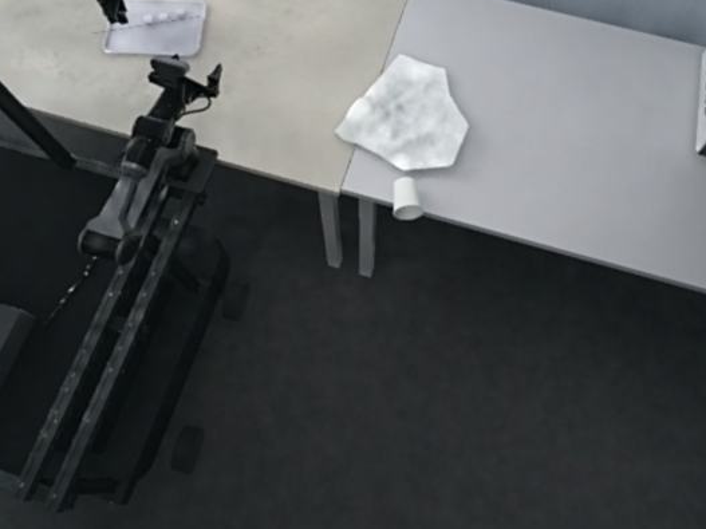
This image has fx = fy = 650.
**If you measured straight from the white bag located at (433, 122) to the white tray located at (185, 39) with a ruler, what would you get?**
72 centimetres

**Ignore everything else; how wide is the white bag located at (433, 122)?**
26 centimetres

